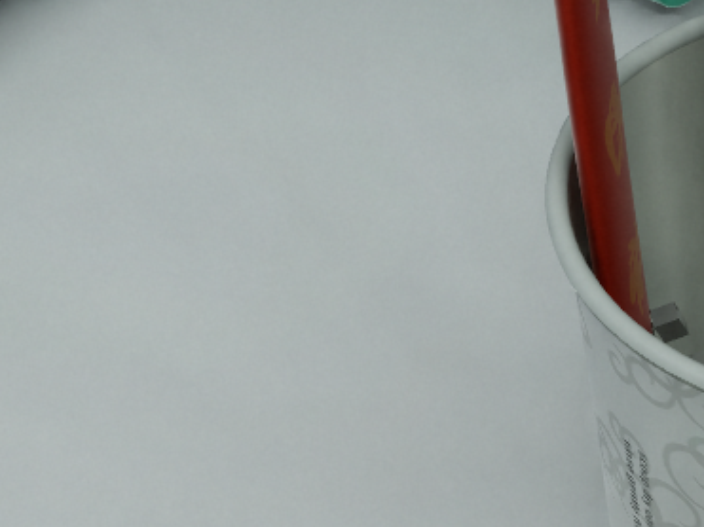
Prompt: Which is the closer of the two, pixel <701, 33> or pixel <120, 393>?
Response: Pixel <701, 33>.

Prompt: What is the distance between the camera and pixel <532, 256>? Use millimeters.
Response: 725 millimetres.

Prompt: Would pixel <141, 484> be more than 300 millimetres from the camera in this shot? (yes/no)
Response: Yes.

